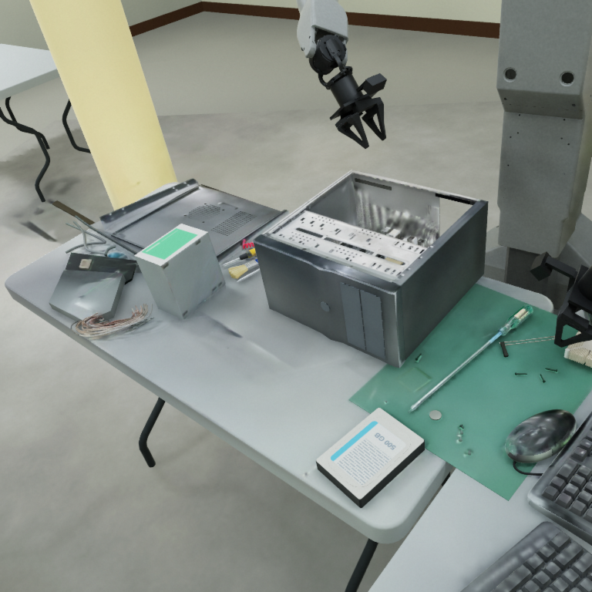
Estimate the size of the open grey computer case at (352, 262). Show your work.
Actual size ≈ 44.8 cm
Endpoints: (253, 239), (468, 290)
Apparent size = √((468 − 253)² + (290 − 239)²) = 221 px
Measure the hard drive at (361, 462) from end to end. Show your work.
Actual size ≈ 14.8 cm
Endpoints: (336, 486), (403, 424)
Apparent size = √((403 − 336)² + (486 − 424)²) = 91 px
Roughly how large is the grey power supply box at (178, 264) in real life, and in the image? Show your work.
Actual size ≈ 17.6 cm
Endpoints: (160, 237), (204, 302)
Apparent size = √((204 − 160)² + (302 − 237)²) = 78 px
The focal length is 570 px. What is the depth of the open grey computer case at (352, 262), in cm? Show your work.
Depth = focal length × actual size ÷ apparent size = 570 × 44.8 ÷ 221 = 115.5 cm
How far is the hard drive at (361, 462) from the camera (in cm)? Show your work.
Depth = focal length × actual size ÷ apparent size = 570 × 14.8 ÷ 91 = 92.7 cm
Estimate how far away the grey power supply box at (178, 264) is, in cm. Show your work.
Depth = focal length × actual size ÷ apparent size = 570 × 17.6 ÷ 78 = 128.6 cm
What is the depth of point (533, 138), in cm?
137.7
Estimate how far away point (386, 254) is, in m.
1.045
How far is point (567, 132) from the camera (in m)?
1.320
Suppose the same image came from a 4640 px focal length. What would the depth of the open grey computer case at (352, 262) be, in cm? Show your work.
Depth = focal length × actual size ÷ apparent size = 4640 × 44.8 ÷ 221 = 940.6 cm
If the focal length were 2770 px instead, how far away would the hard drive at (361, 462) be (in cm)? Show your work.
Depth = focal length × actual size ÷ apparent size = 2770 × 14.8 ÷ 91 = 450.5 cm
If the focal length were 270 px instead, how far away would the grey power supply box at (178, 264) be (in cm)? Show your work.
Depth = focal length × actual size ÷ apparent size = 270 × 17.6 ÷ 78 = 60.9 cm
